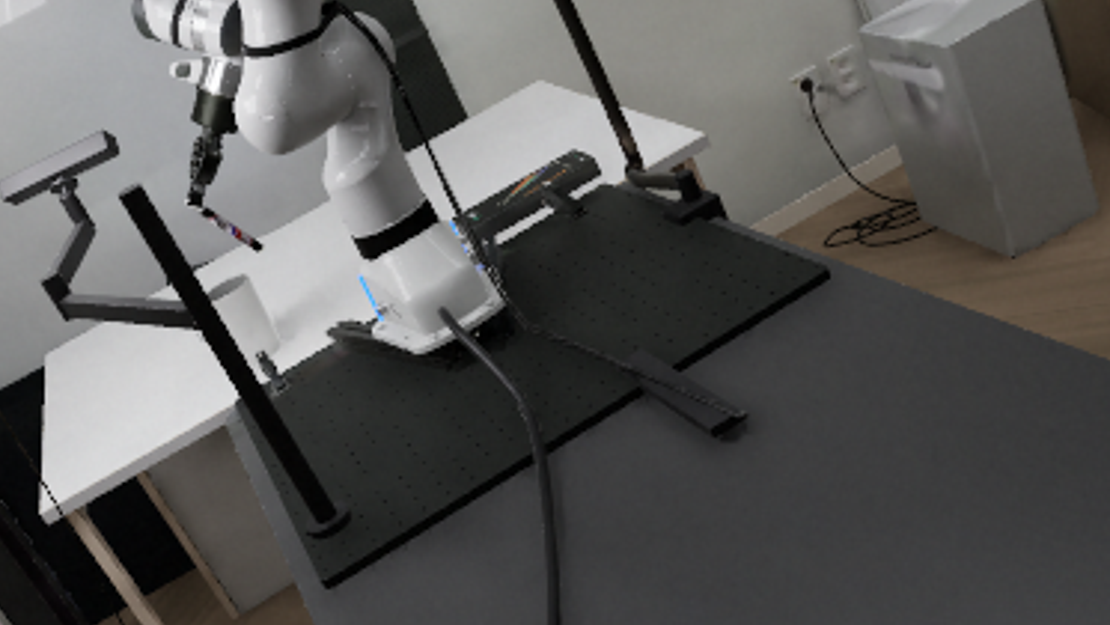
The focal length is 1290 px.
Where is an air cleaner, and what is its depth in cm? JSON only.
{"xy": [980, 69], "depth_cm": 259.4}
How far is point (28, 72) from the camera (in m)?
2.799
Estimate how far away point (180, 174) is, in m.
2.943
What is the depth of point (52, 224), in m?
2.904
